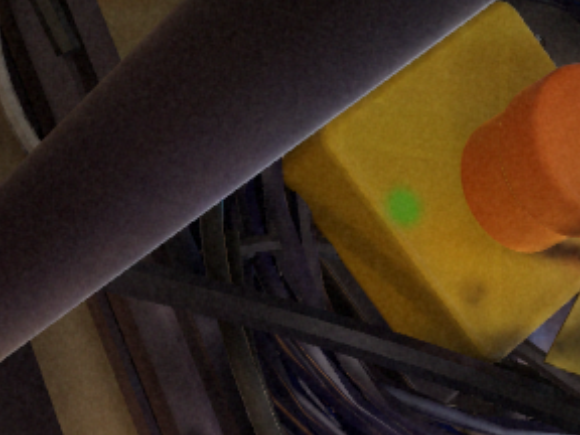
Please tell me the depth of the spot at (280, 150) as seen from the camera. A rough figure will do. 30 cm
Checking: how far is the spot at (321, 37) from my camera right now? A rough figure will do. 26 cm
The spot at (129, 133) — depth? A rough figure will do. 31 cm
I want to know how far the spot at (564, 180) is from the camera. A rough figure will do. 47 cm
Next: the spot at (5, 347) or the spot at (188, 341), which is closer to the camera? The spot at (5, 347)
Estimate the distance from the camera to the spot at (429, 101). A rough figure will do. 51 cm
